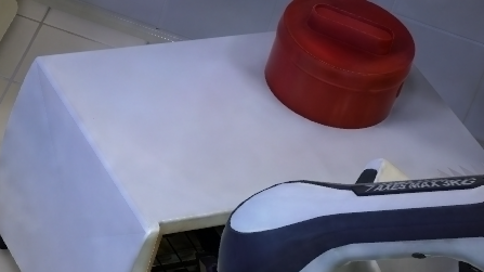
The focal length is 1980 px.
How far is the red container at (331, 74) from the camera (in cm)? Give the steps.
Real size ≈ 11.7 cm
Edges: (274, 41), (404, 80)
Size in pixels = √((404 − 274)² + (80 − 41)²) = 136 px
Depth = focal length × real size ÷ size in pixels = 1980 × 11.7 ÷ 136 = 170.3 cm
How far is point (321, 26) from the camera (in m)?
1.707
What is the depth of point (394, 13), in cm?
201.1
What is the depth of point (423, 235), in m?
1.287
